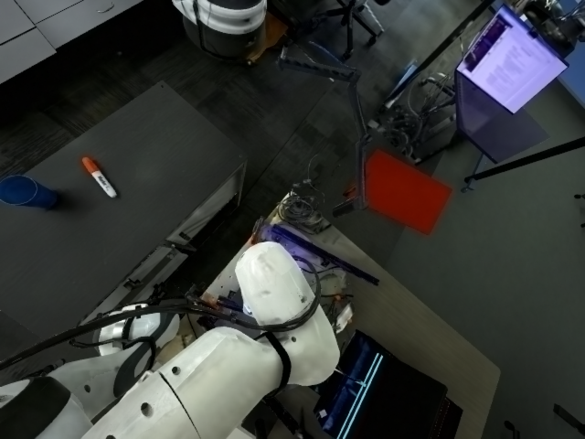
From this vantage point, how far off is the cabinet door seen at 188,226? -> Around 806 millimeters.
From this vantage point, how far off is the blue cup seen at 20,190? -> Around 557 millimeters.
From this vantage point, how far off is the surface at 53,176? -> Around 611 millimeters.
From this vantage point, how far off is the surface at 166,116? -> Around 728 millimeters.
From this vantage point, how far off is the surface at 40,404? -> Around 208 millimeters.
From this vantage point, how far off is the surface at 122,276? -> Around 615 millimeters.
